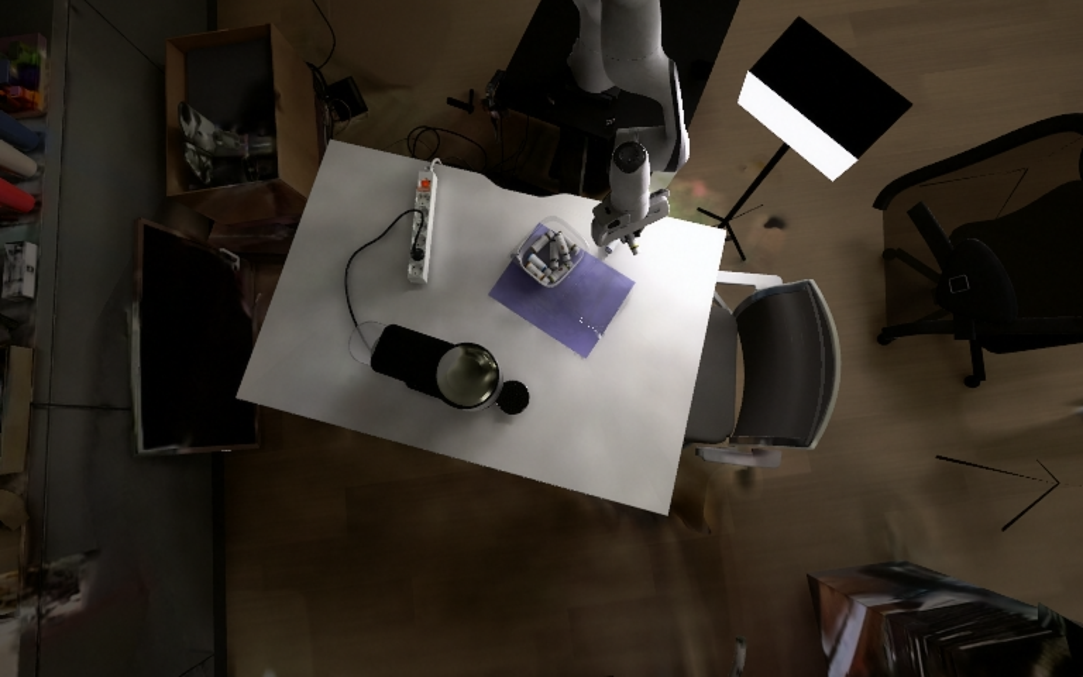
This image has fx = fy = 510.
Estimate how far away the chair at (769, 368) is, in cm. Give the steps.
Real size ≈ 50.7 cm
Opposite edges: (750, 466), (787, 283)
Size in pixels = √((787 − 750)² + (466 − 283)²) = 187 px
Depth = focal length × real size / size in pixels = 510 × 50.7 / 187 = 138.3 cm
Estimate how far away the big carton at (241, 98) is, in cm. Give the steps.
Real size ≈ 71.8 cm
Opposite edges: (240, 26), (243, 221)
Size in pixels = √((243 − 240)² + (221 − 26)²) = 195 px
Depth = focal length × real size / size in pixels = 510 × 71.8 / 195 = 187.8 cm
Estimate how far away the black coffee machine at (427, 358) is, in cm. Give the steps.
Real size ≈ 28.8 cm
Opposite edges: (379, 338), (500, 390)
Size in pixels = √((500 − 379)² + (390 − 338)²) = 132 px
Depth = focal length × real size / size in pixels = 510 × 28.8 / 132 = 111.3 cm
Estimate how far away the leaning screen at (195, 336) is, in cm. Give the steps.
Real size ≈ 82.6 cm
Opposite edges: (195, 236), (195, 452)
Size in pixels = 452 − 236 = 216 px
Depth = focal length × real size / size in pixels = 510 × 82.6 / 216 = 195.0 cm
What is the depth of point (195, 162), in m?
1.76
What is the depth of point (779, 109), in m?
1.18
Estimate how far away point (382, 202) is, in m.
1.49
